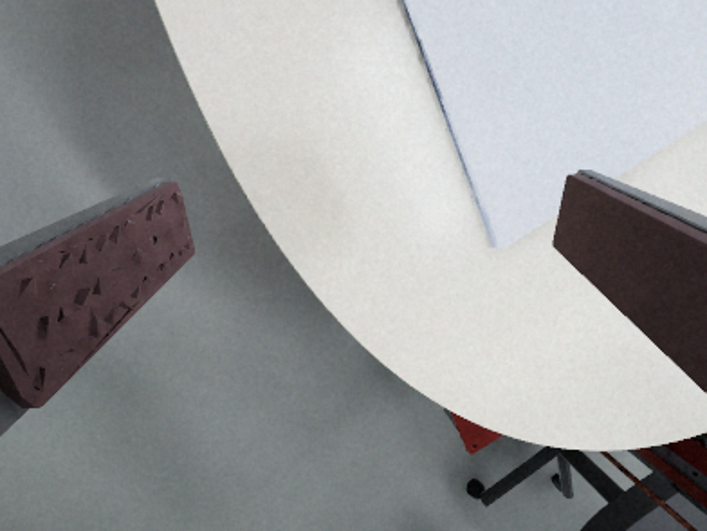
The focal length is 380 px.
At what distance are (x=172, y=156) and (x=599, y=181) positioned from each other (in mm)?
833

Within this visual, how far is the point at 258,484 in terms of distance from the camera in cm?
105.2

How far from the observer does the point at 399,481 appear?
1175mm

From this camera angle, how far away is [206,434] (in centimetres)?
97.1

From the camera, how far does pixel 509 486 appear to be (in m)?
1.154

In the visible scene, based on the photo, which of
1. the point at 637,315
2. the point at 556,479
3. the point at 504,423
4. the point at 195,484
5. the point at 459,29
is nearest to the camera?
the point at 637,315

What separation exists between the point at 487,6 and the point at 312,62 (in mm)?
84

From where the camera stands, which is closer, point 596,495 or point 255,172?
point 255,172

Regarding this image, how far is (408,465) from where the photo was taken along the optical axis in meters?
1.164

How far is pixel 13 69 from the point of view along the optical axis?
692mm

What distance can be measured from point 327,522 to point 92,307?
1.335 metres

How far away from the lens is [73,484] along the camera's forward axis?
36.55 inches

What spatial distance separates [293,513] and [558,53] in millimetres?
1273

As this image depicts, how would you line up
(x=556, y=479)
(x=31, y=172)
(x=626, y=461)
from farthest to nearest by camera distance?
(x=626, y=461), (x=556, y=479), (x=31, y=172)

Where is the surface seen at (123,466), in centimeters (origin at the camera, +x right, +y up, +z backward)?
(-54.7, -48.4, -94.5)

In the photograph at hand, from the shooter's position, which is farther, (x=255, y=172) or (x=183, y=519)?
(x=183, y=519)

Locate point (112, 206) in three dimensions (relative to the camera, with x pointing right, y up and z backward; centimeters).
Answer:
(-4.6, 1.1, -7.7)

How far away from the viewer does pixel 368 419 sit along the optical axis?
3.537 feet

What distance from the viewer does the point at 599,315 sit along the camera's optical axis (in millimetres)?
249

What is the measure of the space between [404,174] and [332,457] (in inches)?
42.53

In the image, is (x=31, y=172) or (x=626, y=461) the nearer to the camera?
(x=31, y=172)

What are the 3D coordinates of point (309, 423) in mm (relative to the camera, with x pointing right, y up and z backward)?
(-115, -429, -1034)

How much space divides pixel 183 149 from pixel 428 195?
0.720 metres
